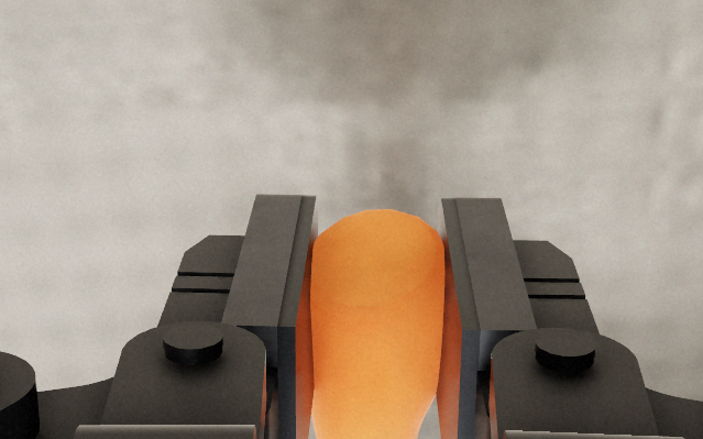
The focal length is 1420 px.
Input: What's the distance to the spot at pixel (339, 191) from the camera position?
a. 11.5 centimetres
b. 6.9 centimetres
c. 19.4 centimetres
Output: c.
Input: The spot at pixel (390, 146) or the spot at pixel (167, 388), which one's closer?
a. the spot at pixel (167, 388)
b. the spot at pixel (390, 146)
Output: a.
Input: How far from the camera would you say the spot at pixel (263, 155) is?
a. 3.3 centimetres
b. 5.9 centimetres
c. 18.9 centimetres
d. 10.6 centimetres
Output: c.
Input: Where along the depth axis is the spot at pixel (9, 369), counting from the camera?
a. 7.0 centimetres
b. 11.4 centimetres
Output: b.
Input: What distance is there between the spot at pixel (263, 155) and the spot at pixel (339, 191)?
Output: 1.2 centimetres
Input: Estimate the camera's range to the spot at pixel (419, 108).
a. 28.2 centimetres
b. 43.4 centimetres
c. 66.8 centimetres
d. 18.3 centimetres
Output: d.
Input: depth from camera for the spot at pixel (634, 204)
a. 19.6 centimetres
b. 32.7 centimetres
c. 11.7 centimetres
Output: a.
